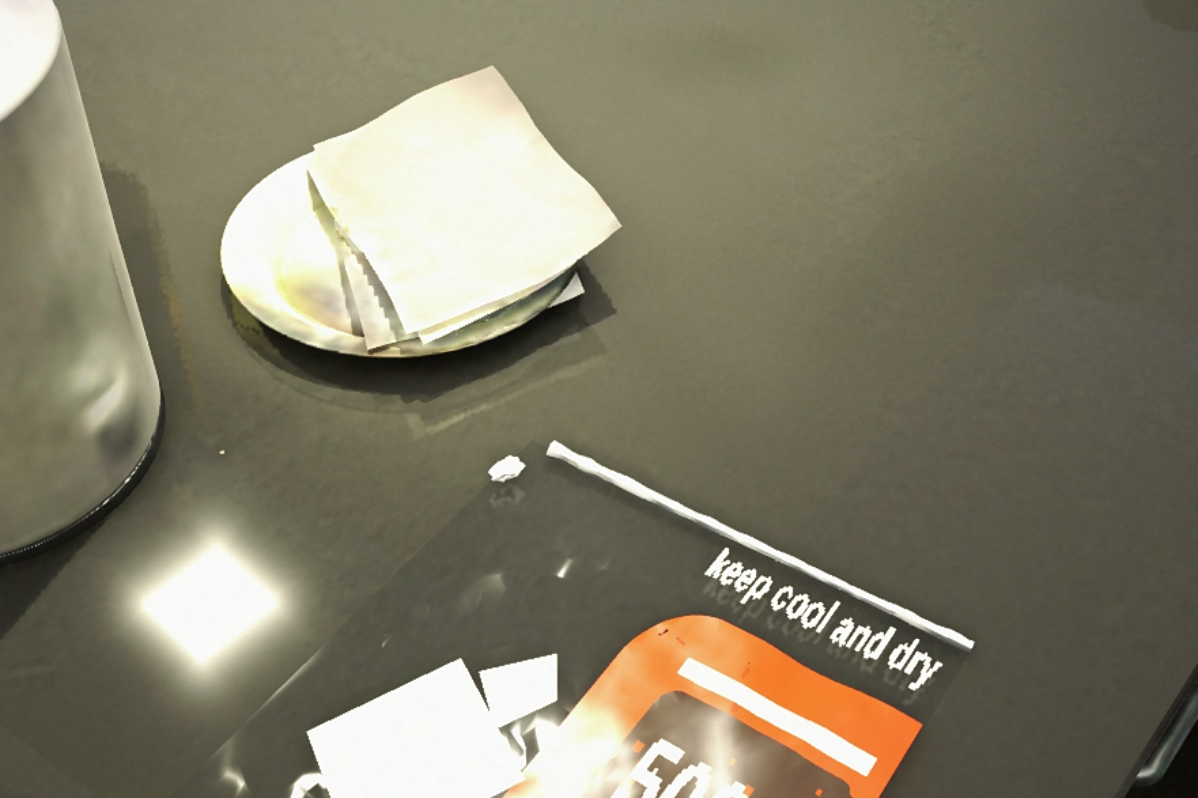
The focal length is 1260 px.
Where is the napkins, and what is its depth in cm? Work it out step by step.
Position in the image: (503, 219)
Opposite edges: (344, 260), (557, 155)
Apparent size = sqrt((557 - 344)**2 + (260 - 155)**2) = 237 px
Physical size ~ 13.8 cm
Distance from the camera = focal length * physical size / apparent size = 1260 * 13.8 / 237 = 73.4 cm
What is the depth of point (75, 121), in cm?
50.1
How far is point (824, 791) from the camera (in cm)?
48.5
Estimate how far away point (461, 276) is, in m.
0.655
